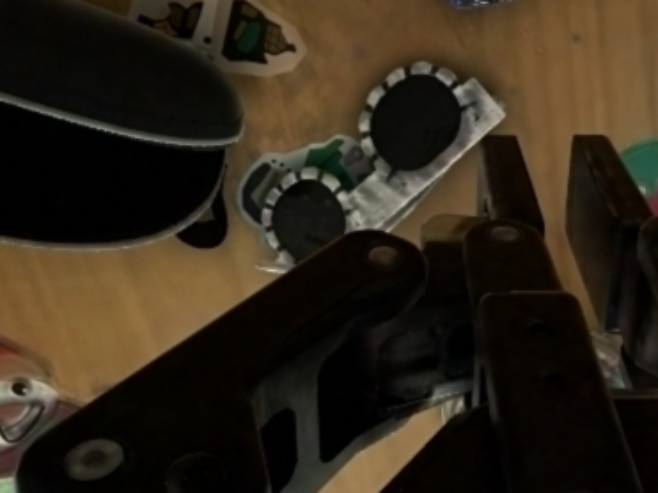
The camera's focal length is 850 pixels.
**Where does the point at (187,75) sit laterally compared with the fingertips in cm?**
I'd say 9.9 centimetres left.

**Sideways distance, fingertips to the sunglasses located at (392,126) in cm?**
3.0 centimetres left, approximately.

**how far away is the sunglasses located at (392,126) from the camera in this shot
(in cm)**
33.4 centimetres or so.

